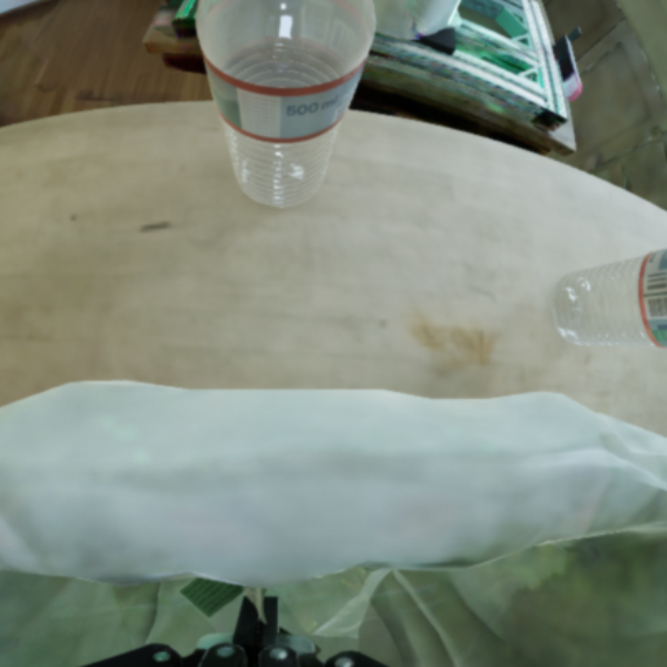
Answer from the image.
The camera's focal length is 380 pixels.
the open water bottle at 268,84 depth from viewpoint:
11 centimetres
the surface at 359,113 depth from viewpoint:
26 centimetres
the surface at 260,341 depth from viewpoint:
24 centimetres
